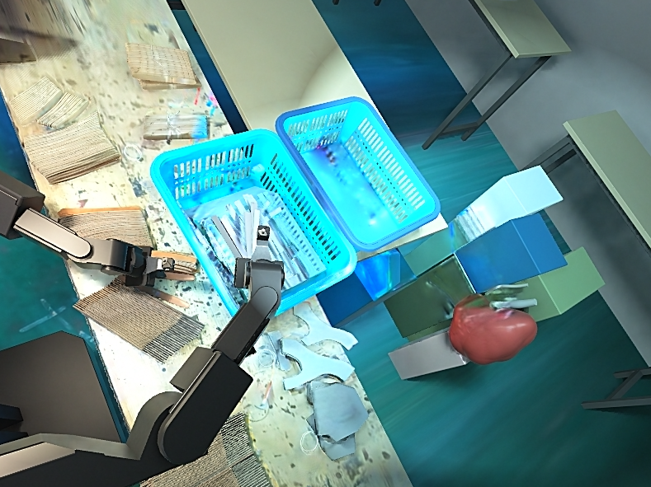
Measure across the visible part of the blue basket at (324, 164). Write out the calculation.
Actual size ≈ 51.0 cm
Edge pixels: (317, 104), (403, 235)
Apparent size = sqrt((403 - 317)^2 + (235 - 104)^2) = 157 px
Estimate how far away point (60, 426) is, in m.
1.363
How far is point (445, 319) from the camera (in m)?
1.955
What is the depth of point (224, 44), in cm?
139.4
